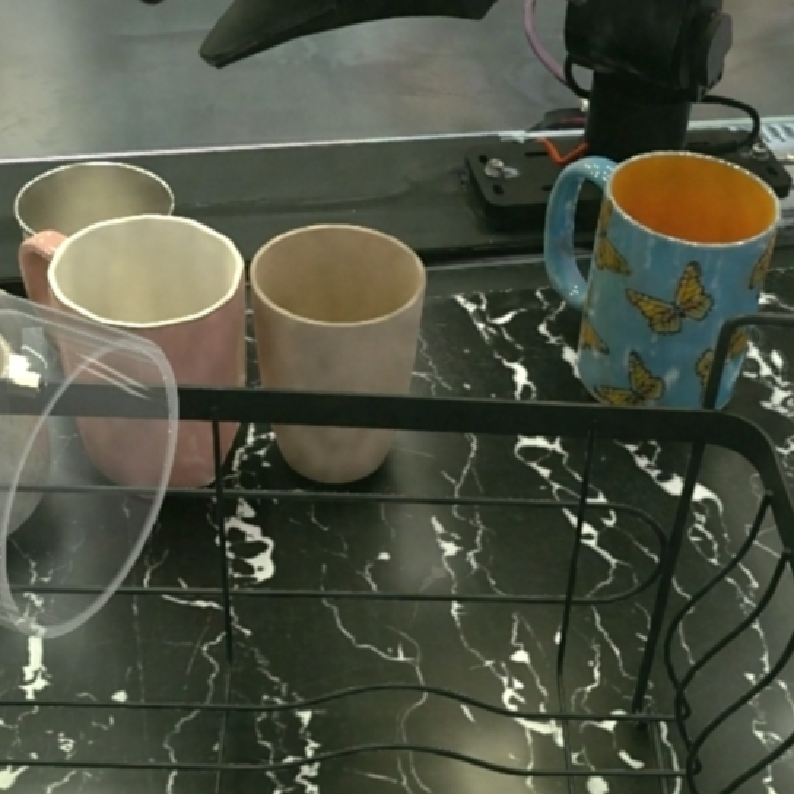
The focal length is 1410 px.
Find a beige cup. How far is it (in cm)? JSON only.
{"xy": [315, 286], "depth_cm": 67.3}
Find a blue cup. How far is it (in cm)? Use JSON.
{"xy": [679, 261], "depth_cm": 65.8}
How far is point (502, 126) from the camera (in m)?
0.95
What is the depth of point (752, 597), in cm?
64.8
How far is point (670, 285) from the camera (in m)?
0.67
